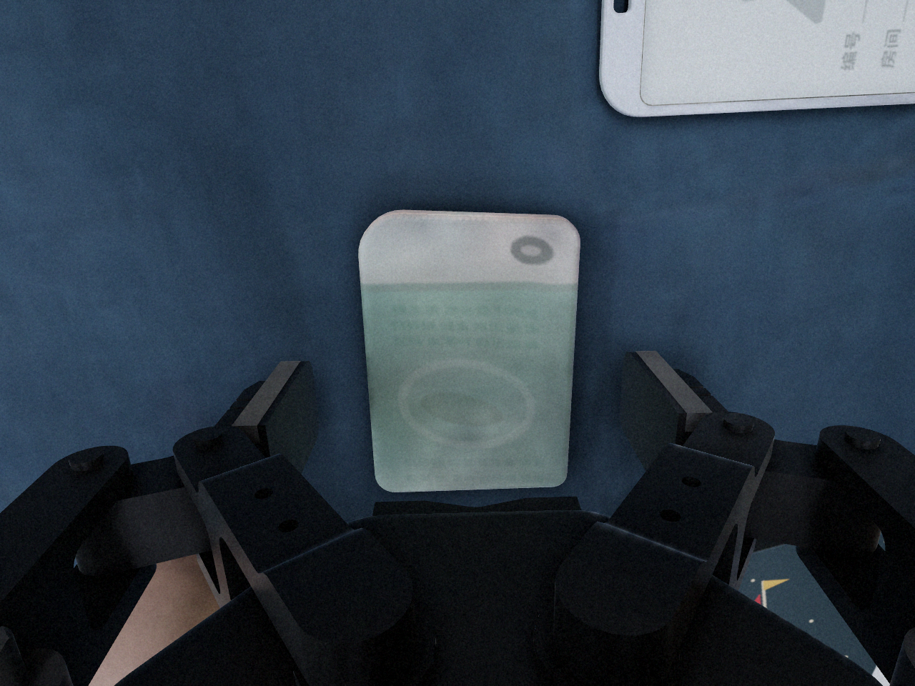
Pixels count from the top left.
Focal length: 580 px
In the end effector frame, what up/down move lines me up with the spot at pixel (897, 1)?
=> Up by 9.0 cm
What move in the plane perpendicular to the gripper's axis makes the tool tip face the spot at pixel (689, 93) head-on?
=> Right by 5.1 cm; up by 7.1 cm
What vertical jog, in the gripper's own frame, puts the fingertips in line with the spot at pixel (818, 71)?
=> Up by 7.6 cm
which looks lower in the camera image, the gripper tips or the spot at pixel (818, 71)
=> The gripper tips
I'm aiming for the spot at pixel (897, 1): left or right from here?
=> Right
